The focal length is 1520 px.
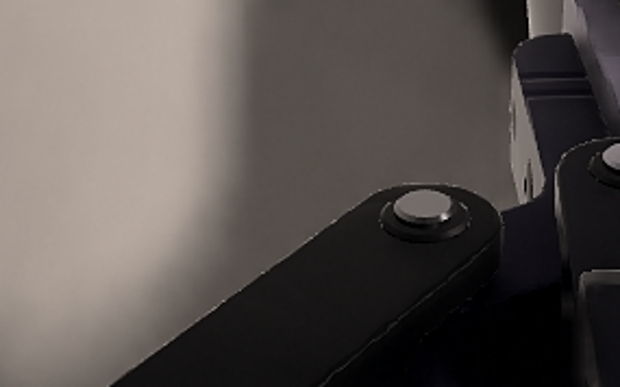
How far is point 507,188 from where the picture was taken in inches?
8.91

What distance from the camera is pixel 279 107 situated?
0.172 m

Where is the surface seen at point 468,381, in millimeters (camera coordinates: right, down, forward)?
(13, 15, 122)

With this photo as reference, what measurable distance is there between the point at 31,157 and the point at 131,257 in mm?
19

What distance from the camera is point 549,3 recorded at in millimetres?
184

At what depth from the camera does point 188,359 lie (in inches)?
4.20

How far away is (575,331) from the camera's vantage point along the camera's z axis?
0.111m

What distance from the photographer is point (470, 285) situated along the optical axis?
11.7 centimetres

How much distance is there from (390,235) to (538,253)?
1.4 cm

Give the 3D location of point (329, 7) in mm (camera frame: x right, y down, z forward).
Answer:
(2, -22, 177)

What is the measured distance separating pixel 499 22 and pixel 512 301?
10.0 cm

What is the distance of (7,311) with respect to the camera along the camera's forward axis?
14.0cm

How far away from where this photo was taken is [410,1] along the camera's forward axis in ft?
0.630

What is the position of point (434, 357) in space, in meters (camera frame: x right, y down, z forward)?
(0.010, 0.013, 0.120)

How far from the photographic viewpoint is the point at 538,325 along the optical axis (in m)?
0.123
